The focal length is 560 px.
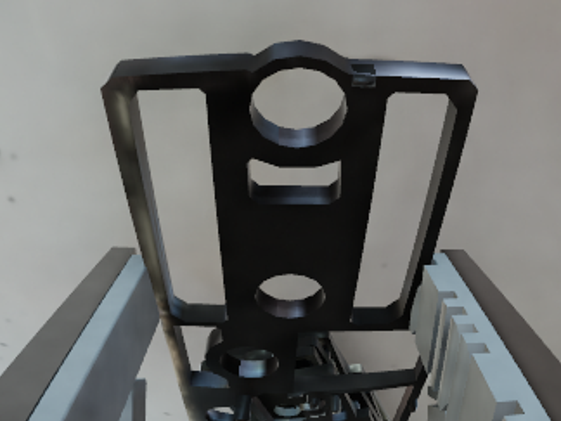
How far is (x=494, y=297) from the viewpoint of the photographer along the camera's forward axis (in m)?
0.063

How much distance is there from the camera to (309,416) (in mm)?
186

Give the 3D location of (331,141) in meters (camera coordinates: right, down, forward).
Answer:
(0.005, -0.007, 0.058)

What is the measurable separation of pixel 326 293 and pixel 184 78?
37 millimetres

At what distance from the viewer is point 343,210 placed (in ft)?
0.215

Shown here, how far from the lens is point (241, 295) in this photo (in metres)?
0.077

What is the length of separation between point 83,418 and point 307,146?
36mm

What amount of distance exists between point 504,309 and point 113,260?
0.167 ft

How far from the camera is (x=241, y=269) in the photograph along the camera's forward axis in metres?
0.073

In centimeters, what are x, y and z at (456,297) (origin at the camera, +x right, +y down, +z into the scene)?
(2.1, 1.0, 6.4)

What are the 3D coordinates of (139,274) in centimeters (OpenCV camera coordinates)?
(-1.8, 0.8, 7.0)

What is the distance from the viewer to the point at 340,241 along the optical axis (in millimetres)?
69

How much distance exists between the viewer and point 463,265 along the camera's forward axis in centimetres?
7.2

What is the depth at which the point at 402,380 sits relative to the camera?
0.094 meters

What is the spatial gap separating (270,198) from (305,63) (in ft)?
0.062

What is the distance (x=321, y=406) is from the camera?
7.13 inches
